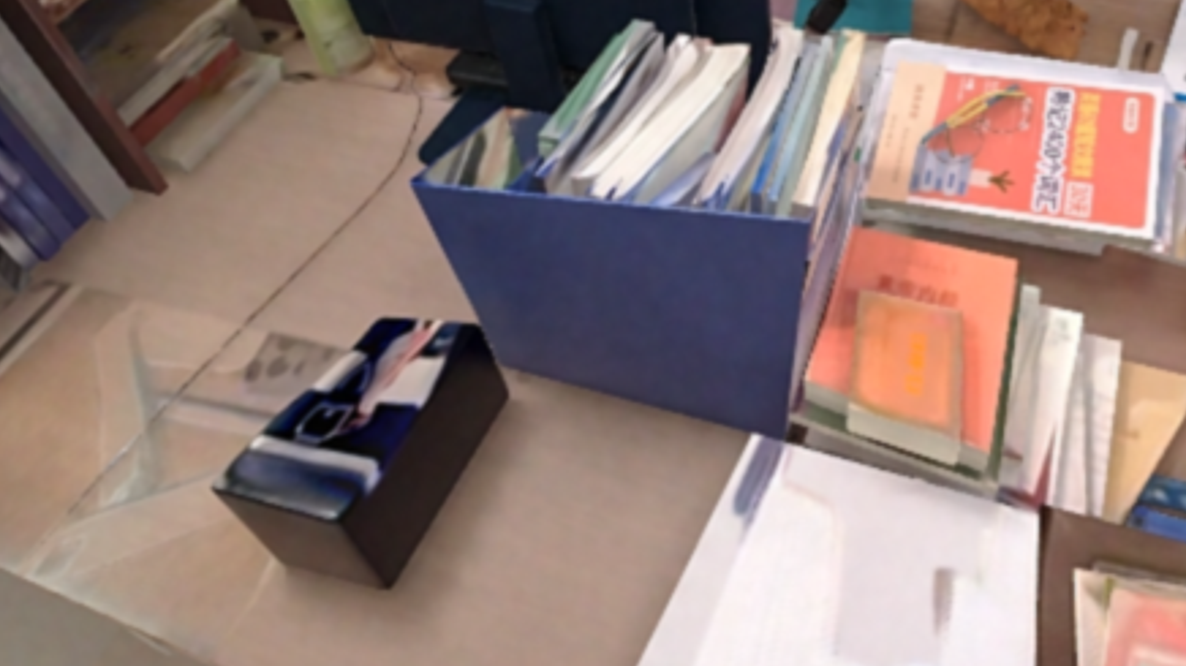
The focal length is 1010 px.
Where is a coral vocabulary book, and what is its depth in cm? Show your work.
Position in the image: (1037, 186)
Edge pixels: (881, 127), (1158, 169)
Size in the image = sqrt((1158 - 881)^2 + (169 - 127)^2) = 280 px
Physical size: about 26.1 cm
Distance from the camera = focal length * physical size / size in the image = 1010 * 26.1 / 280 = 94.1 cm
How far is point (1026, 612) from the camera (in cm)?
72.3
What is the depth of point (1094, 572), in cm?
73.7
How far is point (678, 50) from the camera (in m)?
0.896
